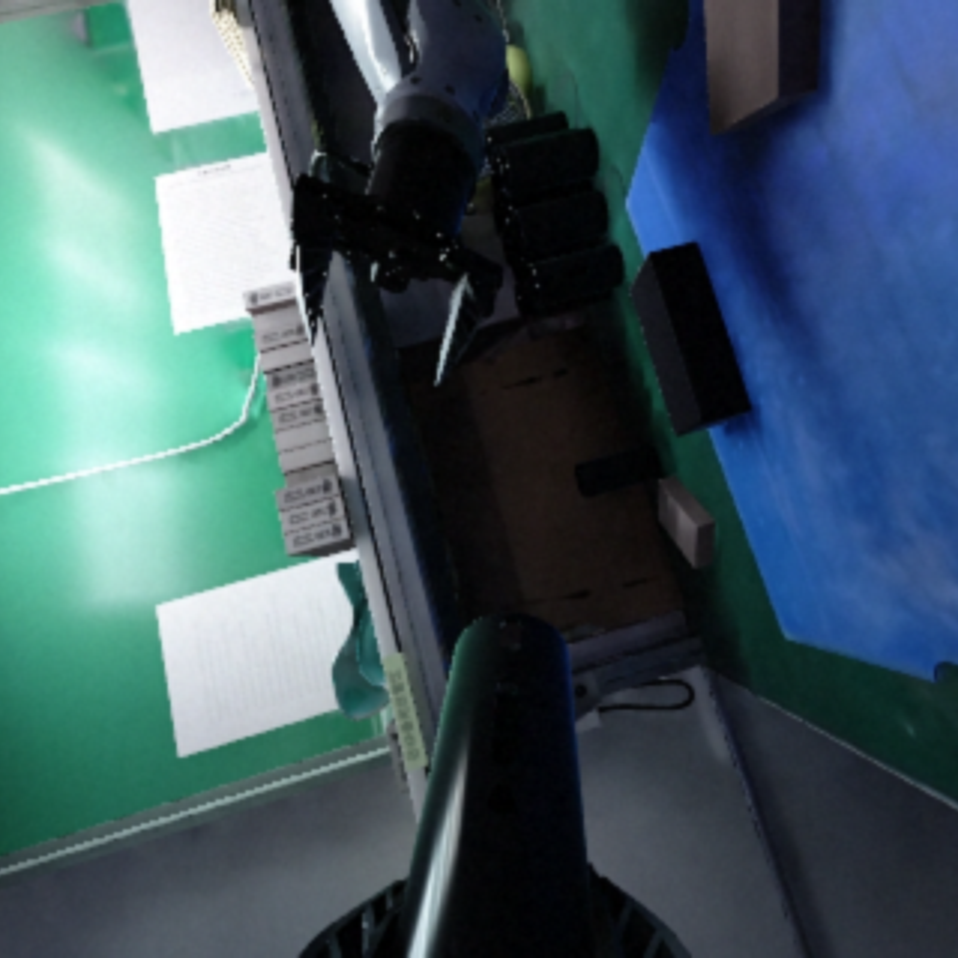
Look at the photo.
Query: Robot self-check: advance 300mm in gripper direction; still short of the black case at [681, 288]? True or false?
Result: false
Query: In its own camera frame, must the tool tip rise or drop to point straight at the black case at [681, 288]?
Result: up
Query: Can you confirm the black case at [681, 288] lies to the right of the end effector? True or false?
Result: true
